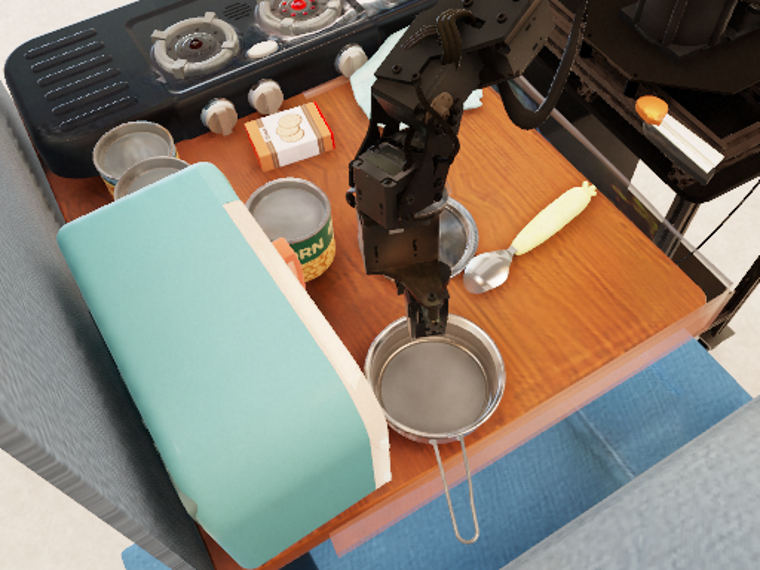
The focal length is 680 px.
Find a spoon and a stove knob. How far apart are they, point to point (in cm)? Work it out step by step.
Spoon: at (484, 275), depth ≈ 54.0 cm
Stove knob: at (275, 98), depth ≈ 64.8 cm
Offset across the image ≈ 24.8 cm
Depth offset = 64.8 - 54.0 = 10.8 cm
Total distance = √(offset across the image² + depth offset²) = √(24.8² + 10.8²) = 27.0 cm
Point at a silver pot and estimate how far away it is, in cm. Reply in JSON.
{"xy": [438, 404], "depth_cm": 49.3}
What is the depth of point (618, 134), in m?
0.699
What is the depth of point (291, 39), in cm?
66.6
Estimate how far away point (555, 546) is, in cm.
37.8
